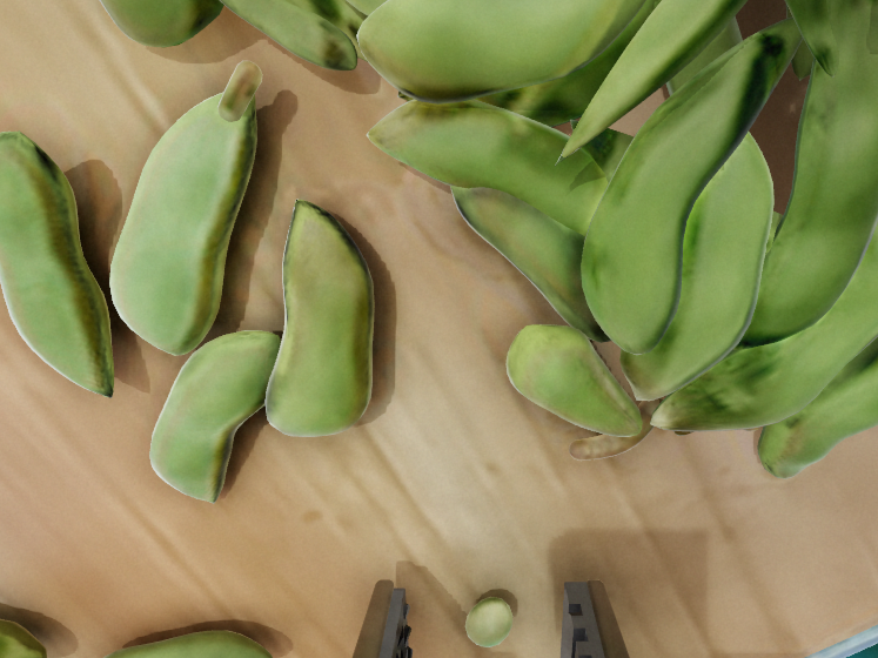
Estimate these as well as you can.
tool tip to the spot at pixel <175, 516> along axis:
0.8 cm.
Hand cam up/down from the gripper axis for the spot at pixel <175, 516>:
Up.
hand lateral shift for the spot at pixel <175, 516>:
6.2 cm left.
